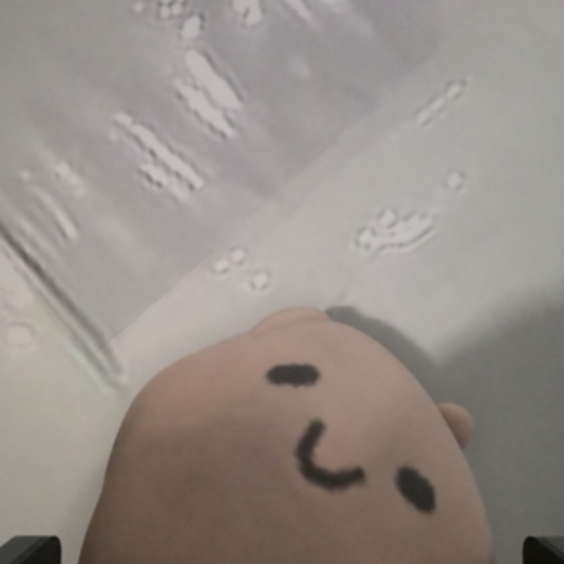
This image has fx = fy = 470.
- Guess how far the point at (557, 362) is from the lens.
- It's about 150 mm away.
- From where this photo was taken, how far away is the point at (302, 63)?
- Approximately 160 mm.
- How far does the camera sit from the point at (13, 161)?
- It's 158 mm away.
- Please report the distance between the lens and the point at (490, 491).
- The camera is 146 mm from the point at (490, 491).
- How far into the scene is the point at (156, 318), counting from the camera?
- Close to 153 mm.
- I need to know: is the point at (139, 544) nearer the camera than the point at (368, 220) is?
- yes
